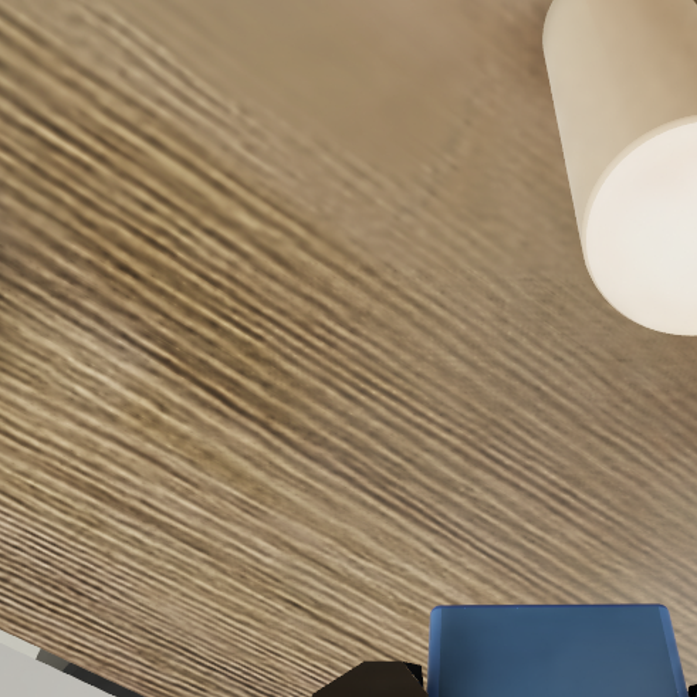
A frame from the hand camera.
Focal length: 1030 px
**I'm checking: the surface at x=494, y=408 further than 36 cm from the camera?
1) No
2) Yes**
1)

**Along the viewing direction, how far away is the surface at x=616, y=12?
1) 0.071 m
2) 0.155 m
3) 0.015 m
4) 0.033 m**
2)

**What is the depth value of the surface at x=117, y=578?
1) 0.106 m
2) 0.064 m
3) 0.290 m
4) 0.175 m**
3)

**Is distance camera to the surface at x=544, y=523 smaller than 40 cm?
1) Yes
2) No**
1)

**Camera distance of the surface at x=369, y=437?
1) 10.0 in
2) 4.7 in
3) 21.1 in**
1)

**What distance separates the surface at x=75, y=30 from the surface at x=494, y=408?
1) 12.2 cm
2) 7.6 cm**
1)

